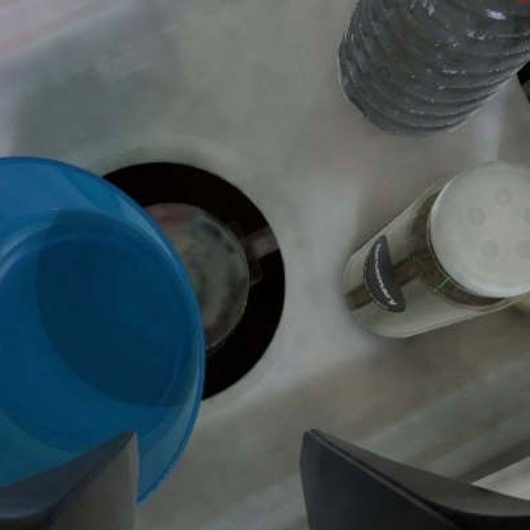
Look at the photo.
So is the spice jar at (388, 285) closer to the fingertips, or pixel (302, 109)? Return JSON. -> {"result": "spice jar at (388, 285)"}
